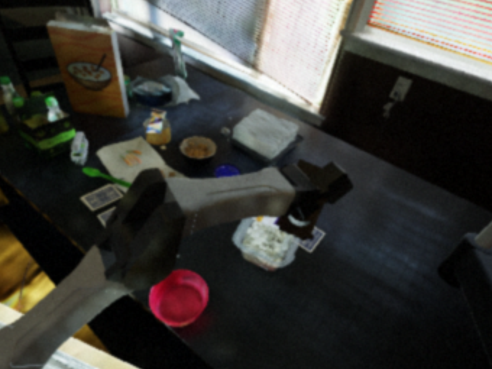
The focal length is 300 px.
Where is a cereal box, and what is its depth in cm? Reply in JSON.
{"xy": [94, 67], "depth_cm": 99.8}
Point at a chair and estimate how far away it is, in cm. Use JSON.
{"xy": [25, 0], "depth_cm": 131.5}
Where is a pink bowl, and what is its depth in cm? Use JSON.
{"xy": [167, 301], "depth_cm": 65.7}
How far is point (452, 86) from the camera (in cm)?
134.0
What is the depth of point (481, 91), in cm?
129.2
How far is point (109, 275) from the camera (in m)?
0.349
